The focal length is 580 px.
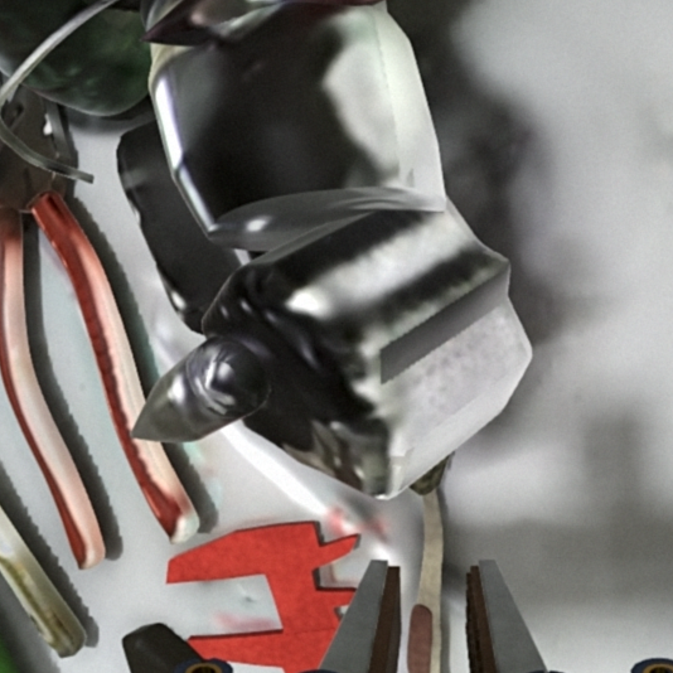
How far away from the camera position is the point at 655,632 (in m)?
0.17

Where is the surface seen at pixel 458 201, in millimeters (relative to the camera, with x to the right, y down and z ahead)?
(37, -42, 173)

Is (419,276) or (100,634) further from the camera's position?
(100,634)

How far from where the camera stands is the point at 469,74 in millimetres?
171

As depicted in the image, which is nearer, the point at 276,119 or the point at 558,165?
the point at 276,119

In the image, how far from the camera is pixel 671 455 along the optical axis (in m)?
0.16

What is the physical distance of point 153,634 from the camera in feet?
0.62

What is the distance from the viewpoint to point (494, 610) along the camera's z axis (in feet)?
0.35

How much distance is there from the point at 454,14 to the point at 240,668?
0.24 metres

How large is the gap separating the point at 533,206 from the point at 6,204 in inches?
7.32

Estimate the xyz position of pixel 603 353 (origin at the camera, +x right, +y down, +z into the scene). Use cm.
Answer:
(8.2, 0.6, 16.7)

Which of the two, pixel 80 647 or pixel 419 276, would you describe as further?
pixel 80 647

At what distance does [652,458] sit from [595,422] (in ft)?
0.08

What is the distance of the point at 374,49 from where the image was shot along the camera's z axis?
0.09m

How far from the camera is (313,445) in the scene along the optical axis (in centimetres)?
11.4

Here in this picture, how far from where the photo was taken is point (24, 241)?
20.1 cm

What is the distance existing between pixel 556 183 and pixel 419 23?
71 millimetres
